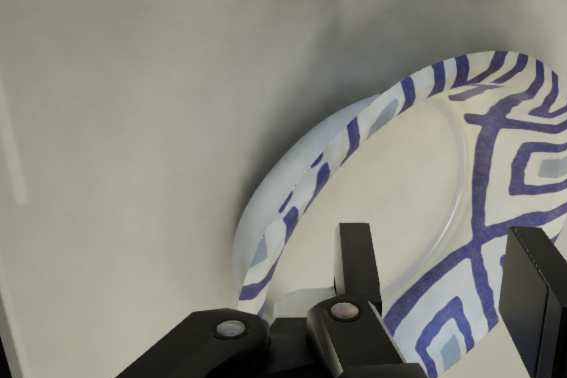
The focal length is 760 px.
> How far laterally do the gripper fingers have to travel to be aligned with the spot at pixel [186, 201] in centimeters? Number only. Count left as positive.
6.5
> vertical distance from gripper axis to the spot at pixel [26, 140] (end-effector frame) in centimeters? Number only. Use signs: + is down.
-1.9
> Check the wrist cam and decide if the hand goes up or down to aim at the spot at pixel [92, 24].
up
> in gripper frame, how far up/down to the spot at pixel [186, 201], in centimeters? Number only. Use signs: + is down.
1.1
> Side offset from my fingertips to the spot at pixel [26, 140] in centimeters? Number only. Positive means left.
10.0
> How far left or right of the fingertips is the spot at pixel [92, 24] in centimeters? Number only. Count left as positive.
8.1
